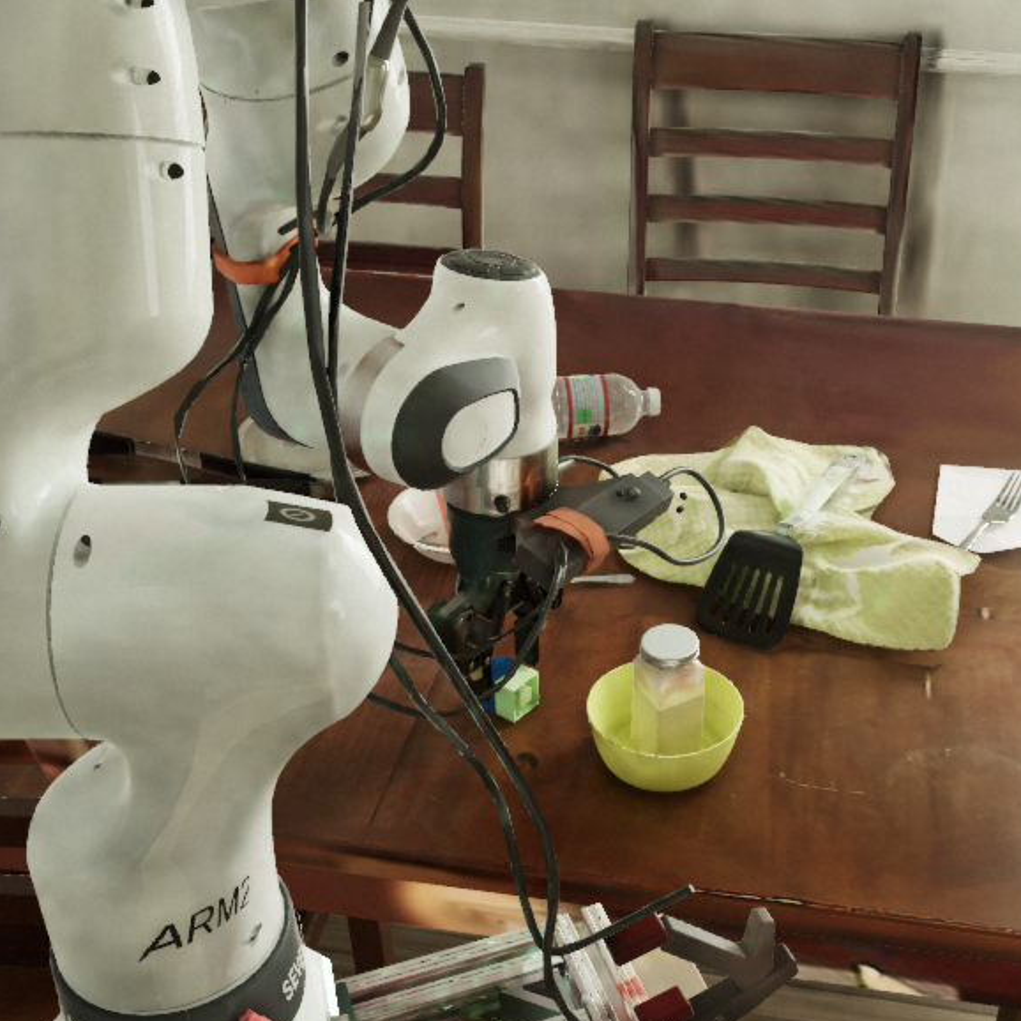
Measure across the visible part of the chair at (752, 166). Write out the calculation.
Actual size ~ 41.0 cm
Endpoints: (630, 161), (909, 174)
Size in pixels = sqrt((909 - 630)**2 + (174 - 161)**2) = 279 px
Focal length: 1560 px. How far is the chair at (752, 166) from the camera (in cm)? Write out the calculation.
Depth = focal length * actual size / size in pixels = 1560 * 41.0 / 279 = 229.2 cm
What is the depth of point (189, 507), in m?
0.639
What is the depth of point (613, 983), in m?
0.957
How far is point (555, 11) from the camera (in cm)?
232.7
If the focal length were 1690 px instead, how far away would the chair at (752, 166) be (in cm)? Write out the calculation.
Depth = focal length * actual size / size in pixels = 1690 * 41.0 / 279 = 248.4 cm
